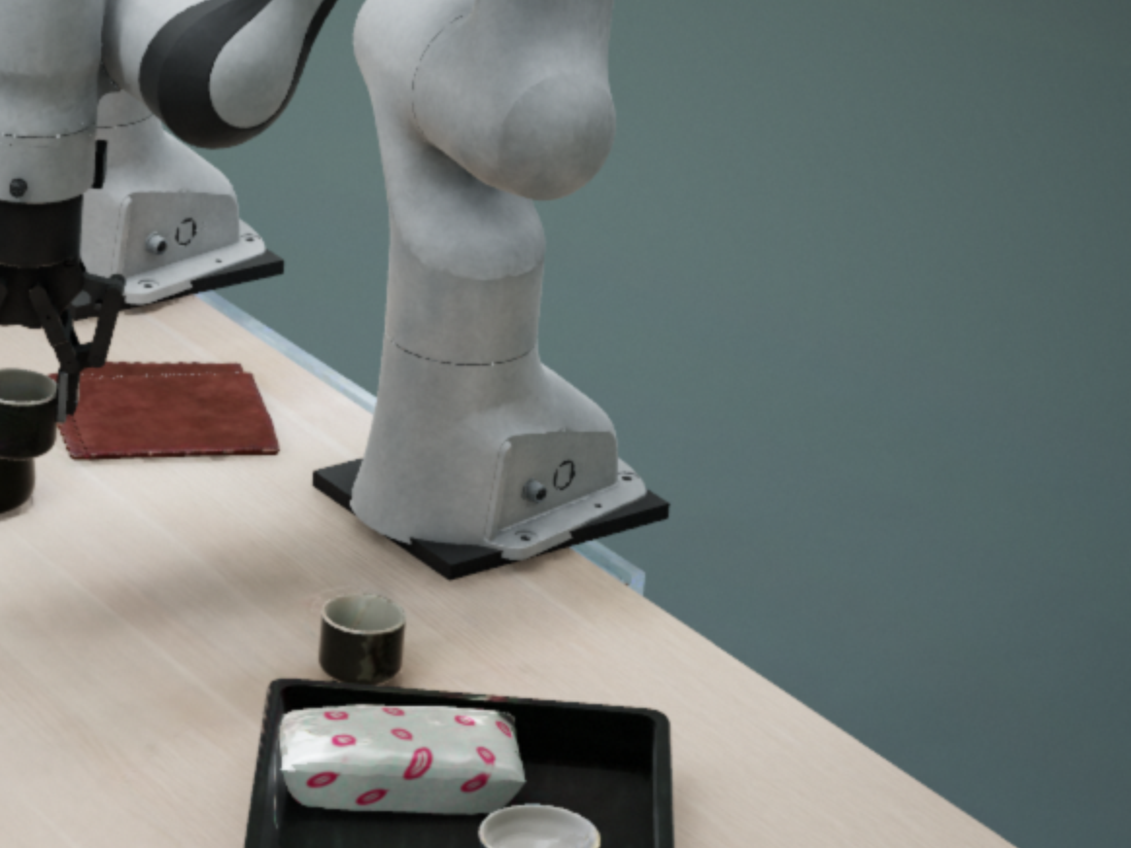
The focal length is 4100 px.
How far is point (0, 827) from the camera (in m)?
2.588
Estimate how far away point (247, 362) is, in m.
3.233
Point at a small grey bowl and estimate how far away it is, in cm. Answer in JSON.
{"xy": [510, 839], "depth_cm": 257.9}
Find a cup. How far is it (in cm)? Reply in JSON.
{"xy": [16, 413], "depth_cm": 271.6}
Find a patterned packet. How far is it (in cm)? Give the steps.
Position in the image: (323, 765)
Opposite edges: (281, 754), (522, 762)
Size in the image = √((522 − 281)² + (762 − 754)²) = 241 px
Actual size ≈ 15.5 cm
Distance from the camera = focal length × actual size / size in the image = 4100 × 15.5 / 241 = 263.7 cm
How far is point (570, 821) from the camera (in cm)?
257.8
